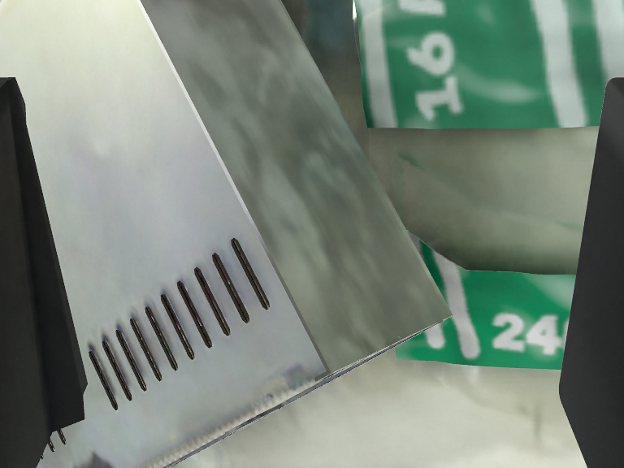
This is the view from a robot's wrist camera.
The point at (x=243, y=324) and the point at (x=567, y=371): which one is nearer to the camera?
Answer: the point at (x=567, y=371)
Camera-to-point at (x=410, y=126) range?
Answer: ~17.9 cm
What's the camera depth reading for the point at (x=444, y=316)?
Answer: ~16.1 cm
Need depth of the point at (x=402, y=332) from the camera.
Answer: ~15.0 cm
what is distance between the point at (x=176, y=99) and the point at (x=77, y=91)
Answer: ~3.5 cm
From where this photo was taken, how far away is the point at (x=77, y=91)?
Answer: ~22.0 cm
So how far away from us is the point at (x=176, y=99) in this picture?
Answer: ~19.8 cm
